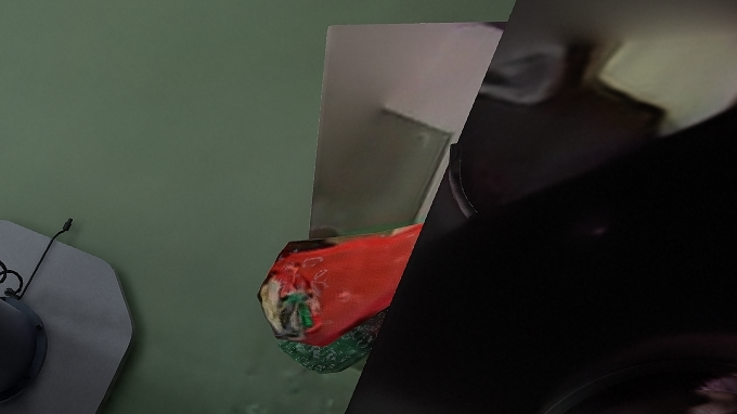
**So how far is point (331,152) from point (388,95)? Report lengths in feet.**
0.5 feet.

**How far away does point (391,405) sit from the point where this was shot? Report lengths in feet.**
3.4 feet.

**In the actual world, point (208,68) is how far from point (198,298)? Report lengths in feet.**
1.7 feet.

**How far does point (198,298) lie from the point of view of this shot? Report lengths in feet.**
6.3 feet.

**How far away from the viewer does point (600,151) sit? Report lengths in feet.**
3.7 feet.

